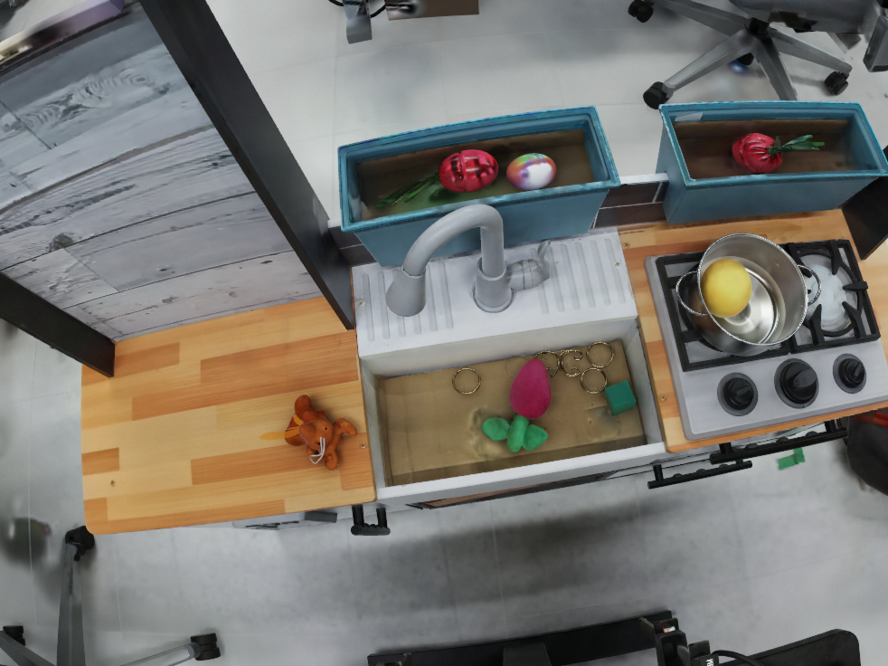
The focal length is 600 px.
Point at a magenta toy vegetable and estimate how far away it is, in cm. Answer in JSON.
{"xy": [532, 392], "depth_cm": 70.7}
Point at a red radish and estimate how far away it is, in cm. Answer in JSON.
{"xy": [750, 147], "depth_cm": 54.9}
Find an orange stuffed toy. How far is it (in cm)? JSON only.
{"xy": [327, 439], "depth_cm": 61.3}
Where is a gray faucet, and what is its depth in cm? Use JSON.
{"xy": [483, 296], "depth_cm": 64.7}
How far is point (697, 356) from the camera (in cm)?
64.9
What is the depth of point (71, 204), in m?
0.403
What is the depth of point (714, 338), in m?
0.604
